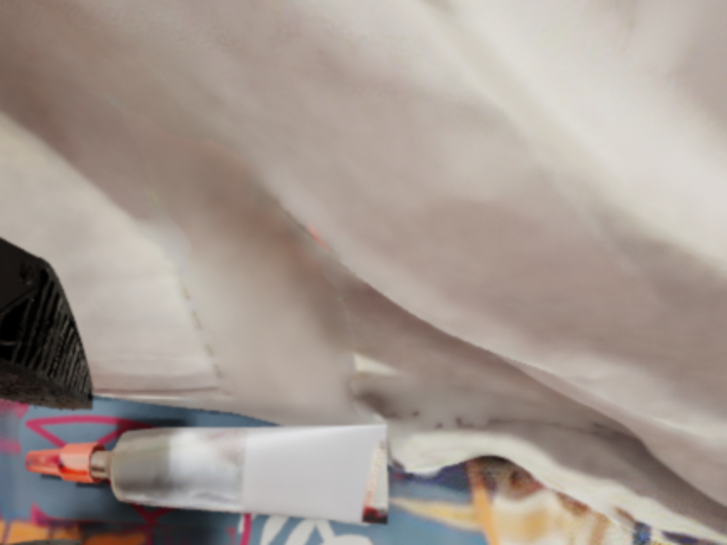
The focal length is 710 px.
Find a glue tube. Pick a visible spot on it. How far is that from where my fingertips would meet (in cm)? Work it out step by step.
Where the fingertips would meet: at (72, 473), depth ≈ 19.4 cm
Glue tube: at (347, 488), depth ≈ 23.3 cm
Ahead = object depth - fingertip depth = 23.3 - 19.4 = 3.9 cm
Right of the fingertips ≈ 7.6 cm
Down from the fingertips ≈ 1.1 cm
Total distance = sqrt(ahead^2 + right^2 + down^2) = sqrt(3.9^2 + 7.6^2 + 1.1^2) = 8.6 cm
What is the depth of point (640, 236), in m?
0.11
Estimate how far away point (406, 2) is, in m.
0.10
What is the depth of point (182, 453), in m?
0.23
